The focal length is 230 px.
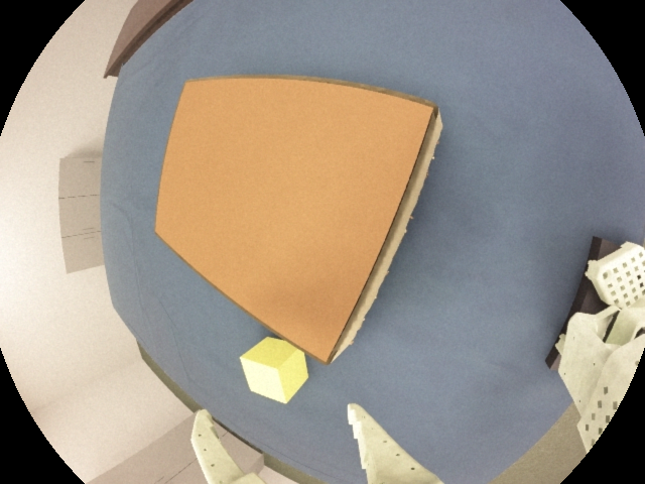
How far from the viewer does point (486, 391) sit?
0.128 metres

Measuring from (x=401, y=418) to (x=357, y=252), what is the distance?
0.173m

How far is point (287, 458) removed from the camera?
0.255m

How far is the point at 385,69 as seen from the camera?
5.06 inches

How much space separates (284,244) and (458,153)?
121mm

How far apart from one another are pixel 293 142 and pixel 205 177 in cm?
8.2

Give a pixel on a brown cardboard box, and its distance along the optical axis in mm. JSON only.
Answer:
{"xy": [273, 227], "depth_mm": 137}

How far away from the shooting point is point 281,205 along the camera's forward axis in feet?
0.435

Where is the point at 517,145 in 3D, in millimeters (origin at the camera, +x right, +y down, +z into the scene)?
(123, -61, 102)

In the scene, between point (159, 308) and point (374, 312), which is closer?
point (374, 312)

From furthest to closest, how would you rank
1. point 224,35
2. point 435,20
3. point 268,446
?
point 268,446, point 224,35, point 435,20

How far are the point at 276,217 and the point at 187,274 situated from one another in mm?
193

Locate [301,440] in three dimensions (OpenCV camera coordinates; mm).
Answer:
(-27, 258, 227)

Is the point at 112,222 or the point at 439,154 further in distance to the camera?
the point at 112,222

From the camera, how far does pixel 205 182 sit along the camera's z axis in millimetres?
159

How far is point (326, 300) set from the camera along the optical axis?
13.0 centimetres

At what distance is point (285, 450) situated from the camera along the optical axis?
250 millimetres

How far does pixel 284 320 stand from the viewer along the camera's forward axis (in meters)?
0.146

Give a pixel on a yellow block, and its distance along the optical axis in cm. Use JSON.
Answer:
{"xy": [266, 364], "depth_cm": 16.4}
